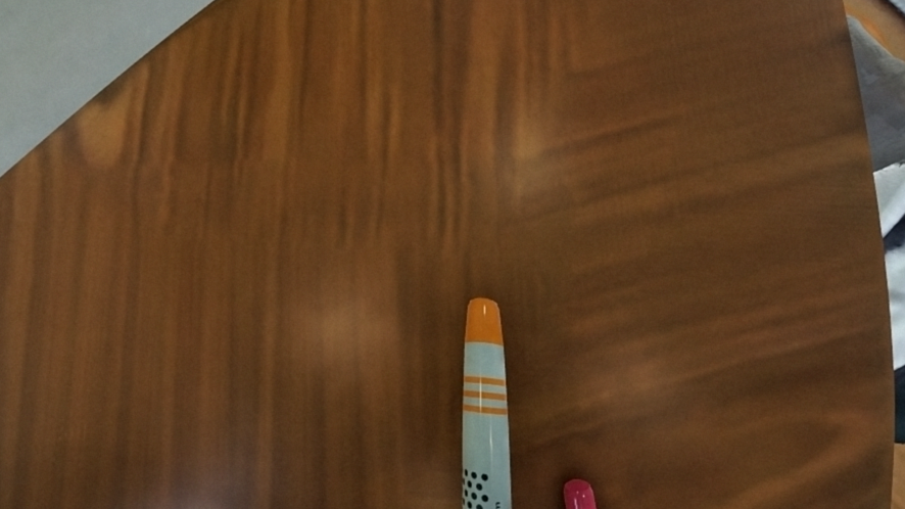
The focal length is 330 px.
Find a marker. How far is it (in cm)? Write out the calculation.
Position in the image: (493, 477)
Edge pixels: (462, 501), (510, 500)
Apparent size = sqrt((510 - 462)**2 + (501 - 500)**2) = 48 px
Actual size ~ 1.1 cm
Distance from the camera = focal length * actual size / apparent size = 330 * 1.1 / 48 = 7.6 cm
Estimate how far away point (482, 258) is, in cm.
12.1
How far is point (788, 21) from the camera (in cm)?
13.0
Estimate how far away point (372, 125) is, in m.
0.128
